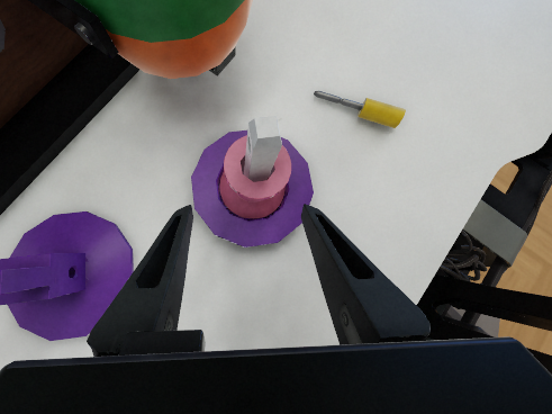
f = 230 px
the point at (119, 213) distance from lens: 7.1 in
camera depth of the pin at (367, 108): 8.9 in
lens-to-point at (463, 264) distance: 13.4 in
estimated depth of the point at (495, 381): 1.9 in
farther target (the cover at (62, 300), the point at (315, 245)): the cover at (62, 300)
